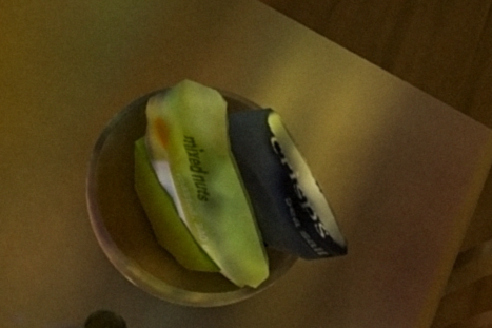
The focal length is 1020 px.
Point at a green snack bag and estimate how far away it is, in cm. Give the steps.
Pixel: (211, 220)
Edge pixels: (165, 90), (214, 272)
Span in pixels = sqrt((214 - 165)^2 + (272 - 90)^2) = 188 px
Real span: about 22.1 cm
Depth = focal length * real span / span in pixels = 1020 * 22.1 / 188 = 119.9 cm
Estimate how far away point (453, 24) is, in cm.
251.0
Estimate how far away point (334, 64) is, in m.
1.48
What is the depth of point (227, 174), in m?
1.08
